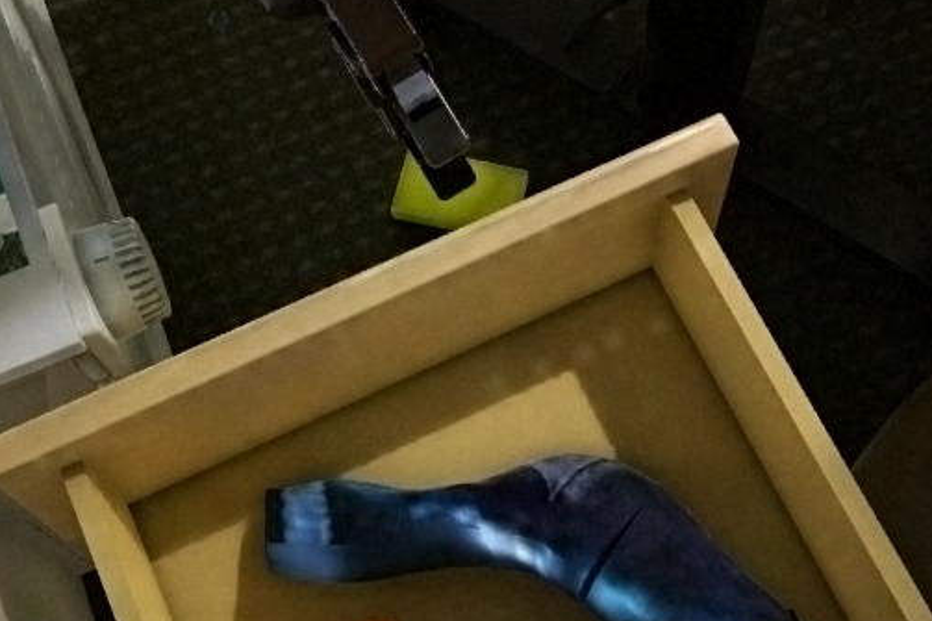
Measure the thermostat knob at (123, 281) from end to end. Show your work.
Physical size: about 6.1 cm
Edges: (101, 224), (143, 329)
Size in the image = sqrt((143 - 101)^2 + (329 - 224)^2) = 113 px
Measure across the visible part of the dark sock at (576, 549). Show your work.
Physical size: about 23.6 cm
Edges: (306, 483), (776, 599)
Size in the image = sqrt((776 - 306)^2 + (599 - 483)^2) = 484 px
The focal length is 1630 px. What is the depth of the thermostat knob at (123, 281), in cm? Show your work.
Depth = focal length * physical size / size in the image = 1630 * 6.1 / 113 = 88.0 cm
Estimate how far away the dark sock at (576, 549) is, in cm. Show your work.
Depth = focal length * physical size / size in the image = 1630 * 23.6 / 484 = 79.5 cm
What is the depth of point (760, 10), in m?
1.270
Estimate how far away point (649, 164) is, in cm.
78.0
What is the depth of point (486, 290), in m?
0.807
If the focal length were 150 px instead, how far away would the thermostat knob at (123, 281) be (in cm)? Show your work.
Depth = focal length * physical size / size in the image = 150 * 6.1 / 113 = 8.1 cm
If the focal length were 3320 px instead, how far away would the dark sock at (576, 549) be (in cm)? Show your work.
Depth = focal length * physical size / size in the image = 3320 * 23.6 / 484 = 161.9 cm
